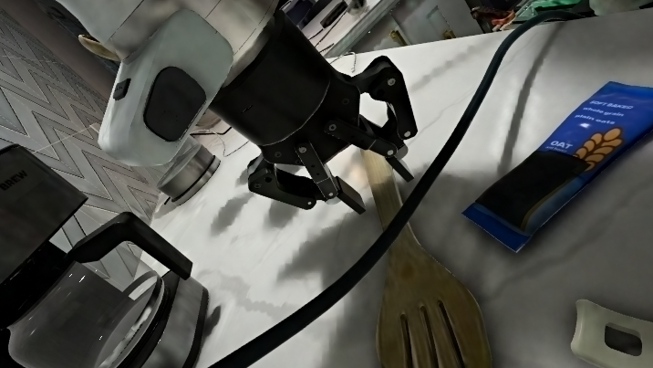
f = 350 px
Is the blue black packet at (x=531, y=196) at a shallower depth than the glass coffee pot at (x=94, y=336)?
Yes
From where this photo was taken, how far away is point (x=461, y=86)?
371mm
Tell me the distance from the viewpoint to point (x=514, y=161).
256mm
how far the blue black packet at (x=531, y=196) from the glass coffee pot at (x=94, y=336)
357mm
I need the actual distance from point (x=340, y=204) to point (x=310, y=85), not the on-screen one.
188mm
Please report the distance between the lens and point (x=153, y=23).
147mm
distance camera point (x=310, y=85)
201mm
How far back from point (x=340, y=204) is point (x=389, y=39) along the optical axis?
678mm
